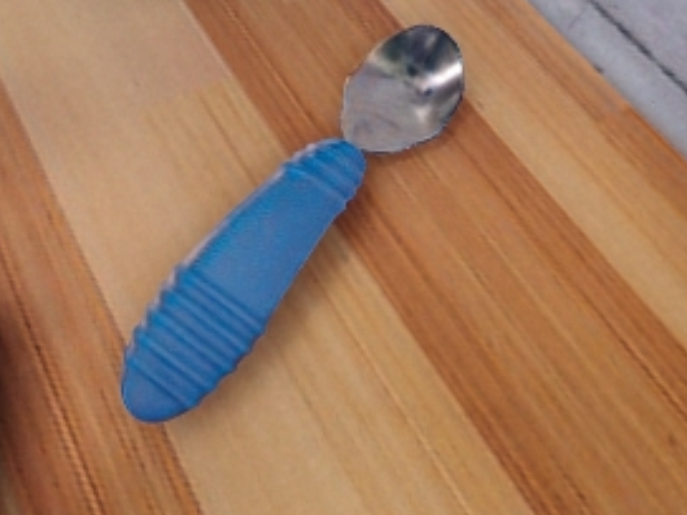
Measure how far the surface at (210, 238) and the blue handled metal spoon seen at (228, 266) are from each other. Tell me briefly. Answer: Straight line: 0.3 inches.
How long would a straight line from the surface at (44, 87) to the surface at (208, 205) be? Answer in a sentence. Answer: The distance is about 2.4 inches.
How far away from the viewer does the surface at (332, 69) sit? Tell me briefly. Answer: 5.4 inches from the camera.
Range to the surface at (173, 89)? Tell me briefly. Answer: 5.0 inches from the camera.
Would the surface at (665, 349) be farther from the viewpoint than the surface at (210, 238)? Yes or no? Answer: Yes.
